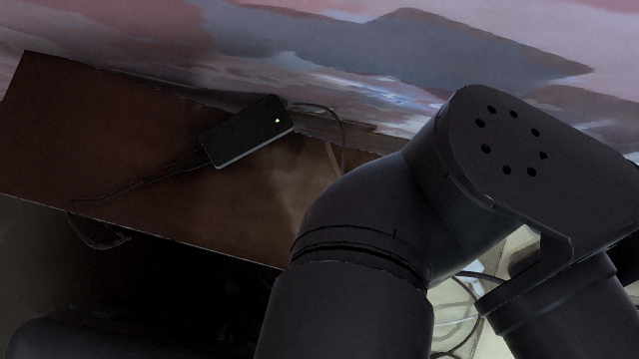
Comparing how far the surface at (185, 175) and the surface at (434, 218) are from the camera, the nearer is the surface at (434, 218).
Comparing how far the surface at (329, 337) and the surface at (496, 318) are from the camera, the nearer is the surface at (329, 337).
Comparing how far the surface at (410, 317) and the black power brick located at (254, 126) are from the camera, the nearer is the surface at (410, 317).
